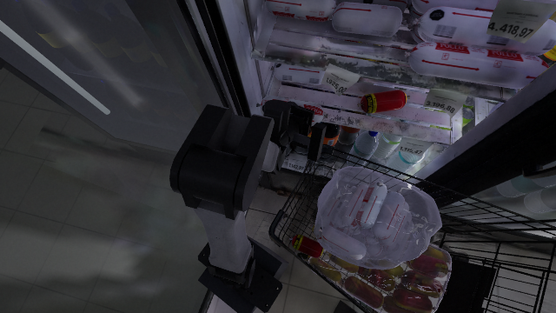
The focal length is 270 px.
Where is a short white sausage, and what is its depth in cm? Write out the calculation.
Position in the image: (381, 19)
Endpoints: (332, 15), (406, 23)
Span in pixels = √((406 - 332)² + (23 - 15)²) = 74 px
Physical span ≈ 18.5 cm
Distance from the camera = focal length × physical span / span in pixels = 270 × 18.5 / 74 = 67.5 cm
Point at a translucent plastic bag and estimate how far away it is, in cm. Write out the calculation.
Position in the image: (422, 219)
Endpoints: (318, 200), (429, 242)
Span in pixels = √((429 - 318)² + (242 - 200)²) = 119 px
Physical span ≈ 38.4 cm
Distance from the camera = focal length × physical span / span in pixels = 270 × 38.4 / 119 = 87.1 cm
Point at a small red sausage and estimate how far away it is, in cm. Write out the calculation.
Position in the image: (307, 246)
Endpoints: (290, 238), (322, 252)
Span in pixels = √((322 - 290)² + (252 - 238)²) = 35 px
Physical span ≈ 13.9 cm
Distance from the camera = focal length × physical span / span in pixels = 270 × 13.9 / 35 = 107.2 cm
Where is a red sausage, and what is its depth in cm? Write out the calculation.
Position in the image: (385, 98)
Endpoints: (358, 105), (410, 97)
Span in pixels = √((410 - 358)² + (105 - 97)²) = 53 px
Physical span ≈ 16.7 cm
Distance from the camera = focal length × physical span / span in pixels = 270 × 16.7 / 53 = 85.1 cm
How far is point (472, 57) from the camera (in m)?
0.588
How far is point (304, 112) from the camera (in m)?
0.680
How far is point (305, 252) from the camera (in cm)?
107.6
